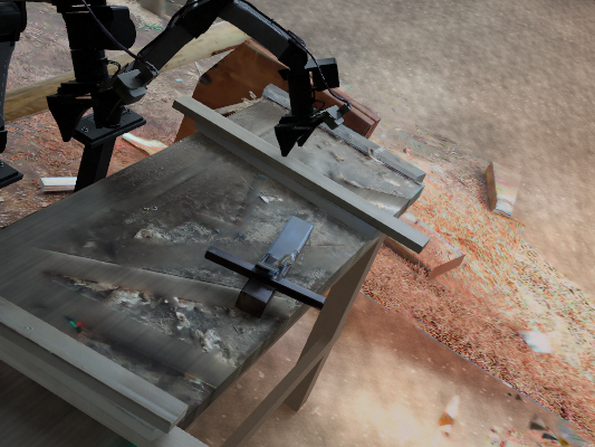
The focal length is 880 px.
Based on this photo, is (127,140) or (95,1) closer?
(95,1)

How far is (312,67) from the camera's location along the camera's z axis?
2149 millimetres

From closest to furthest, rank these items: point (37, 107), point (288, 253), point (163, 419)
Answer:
1. point (163, 419)
2. point (288, 253)
3. point (37, 107)

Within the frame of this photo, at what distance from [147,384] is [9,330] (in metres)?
0.24

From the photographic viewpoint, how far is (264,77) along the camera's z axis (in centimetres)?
341.0

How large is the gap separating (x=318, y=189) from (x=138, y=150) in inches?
63.96

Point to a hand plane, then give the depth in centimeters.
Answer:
[275, 257], 193.5 centimeters

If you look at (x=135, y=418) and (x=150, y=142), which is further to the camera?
(x=150, y=142)

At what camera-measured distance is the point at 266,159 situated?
228.3 centimetres

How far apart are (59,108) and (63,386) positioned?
0.47 meters

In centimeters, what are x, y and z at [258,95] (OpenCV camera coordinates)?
(-15.2, -49.9, 345.6)

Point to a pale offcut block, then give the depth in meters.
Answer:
(69, 181), 3.483 meters

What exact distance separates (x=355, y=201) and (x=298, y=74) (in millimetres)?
351

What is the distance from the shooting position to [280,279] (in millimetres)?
1852

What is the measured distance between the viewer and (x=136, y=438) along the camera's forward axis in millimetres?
1433

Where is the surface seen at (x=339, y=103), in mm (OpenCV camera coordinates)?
(159, -450, 3319)

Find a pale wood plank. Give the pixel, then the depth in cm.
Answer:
[420,240], 218.8 cm

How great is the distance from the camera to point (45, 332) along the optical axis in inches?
57.96

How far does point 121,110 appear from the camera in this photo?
2194mm

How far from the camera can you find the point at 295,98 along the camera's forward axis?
218.4 centimetres
